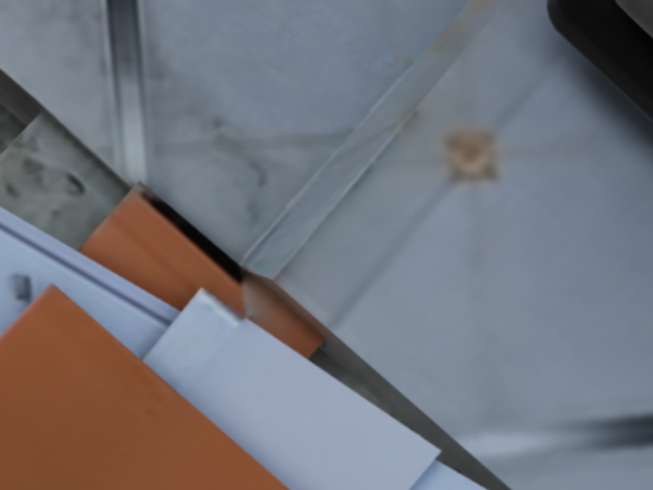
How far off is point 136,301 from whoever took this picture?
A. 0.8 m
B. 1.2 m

B.

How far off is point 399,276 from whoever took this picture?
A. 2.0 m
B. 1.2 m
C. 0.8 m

B.

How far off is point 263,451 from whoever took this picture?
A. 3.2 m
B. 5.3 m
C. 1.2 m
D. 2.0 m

C.

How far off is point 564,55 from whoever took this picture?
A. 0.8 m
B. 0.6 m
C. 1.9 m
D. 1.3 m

D.

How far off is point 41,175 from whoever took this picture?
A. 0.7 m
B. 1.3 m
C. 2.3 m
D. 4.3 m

B.

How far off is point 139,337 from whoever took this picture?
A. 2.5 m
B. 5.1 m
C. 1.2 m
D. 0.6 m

C.

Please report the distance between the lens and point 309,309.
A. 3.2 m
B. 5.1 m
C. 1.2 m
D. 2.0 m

C.

